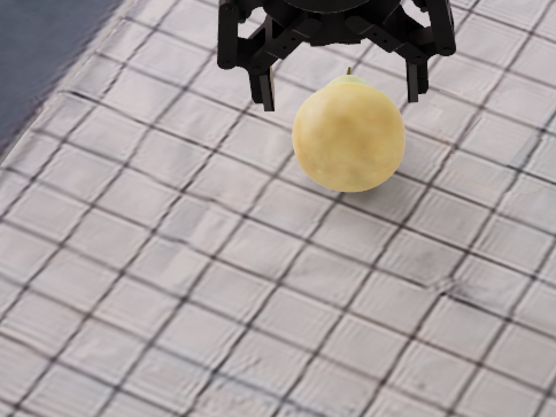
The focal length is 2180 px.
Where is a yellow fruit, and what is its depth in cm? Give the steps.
Location: (337, 128)
Endpoints: (309, 97), (389, 177)
Span in the image = √((389 - 309)² + (177 - 97)²) = 113 px
Physical span ≈ 7.4 cm
Distance = focal length × physical span / span in the image = 2180 × 7.4 / 113 = 142.8 cm
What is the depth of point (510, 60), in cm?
151.5
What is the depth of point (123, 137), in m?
1.49
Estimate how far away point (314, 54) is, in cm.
152.9
